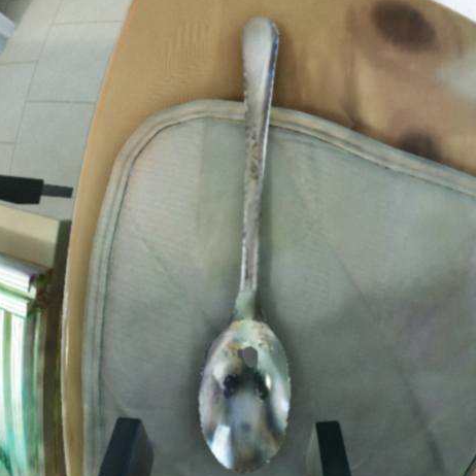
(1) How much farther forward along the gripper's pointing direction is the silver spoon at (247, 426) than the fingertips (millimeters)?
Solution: The remaining forward travel before the fingers are even with the silver spoon is 19 mm.
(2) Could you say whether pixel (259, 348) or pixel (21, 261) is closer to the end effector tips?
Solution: Of pixel (21, 261) and pixel (259, 348), the fingertips are closer to pixel (259, 348).
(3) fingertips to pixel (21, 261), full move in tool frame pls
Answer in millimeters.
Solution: In the gripper's frame, the offset from the fingertips to pixel (21, 261) is 191 mm left, 15 mm down and 167 mm forward.
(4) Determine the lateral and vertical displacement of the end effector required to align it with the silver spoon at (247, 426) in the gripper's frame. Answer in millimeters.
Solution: To line the gripper up with the silver spoon at (247, 426) in its own frame, it should move 6 mm right and 19 mm down.
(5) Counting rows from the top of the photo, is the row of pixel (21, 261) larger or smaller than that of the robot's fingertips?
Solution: The row number is smaller for pixel (21, 261).
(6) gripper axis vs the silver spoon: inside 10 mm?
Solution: no
